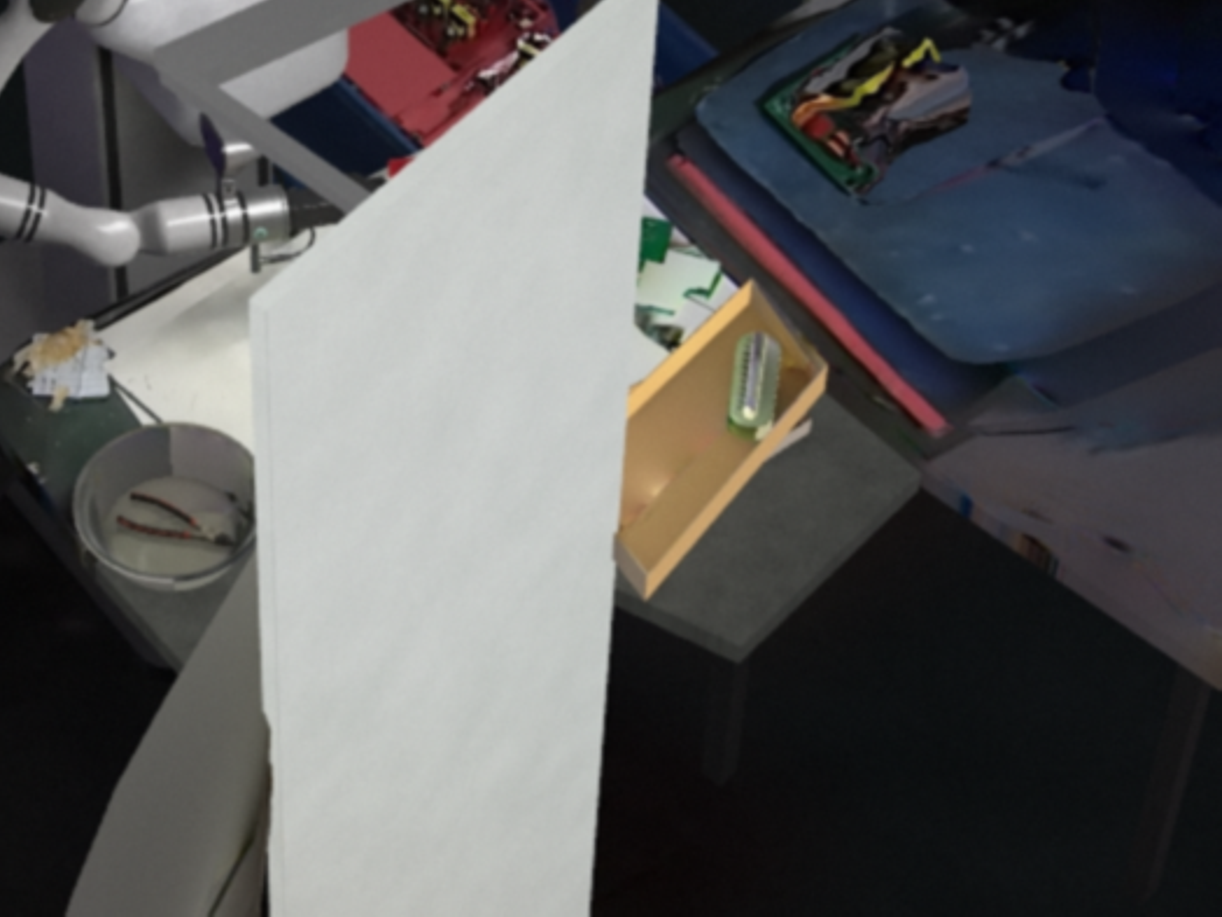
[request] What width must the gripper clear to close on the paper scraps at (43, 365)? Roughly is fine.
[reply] ~0.1 m
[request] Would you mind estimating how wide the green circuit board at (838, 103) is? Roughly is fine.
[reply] ~0.2 m
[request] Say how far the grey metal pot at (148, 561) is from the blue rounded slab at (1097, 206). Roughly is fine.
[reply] ~1.1 m
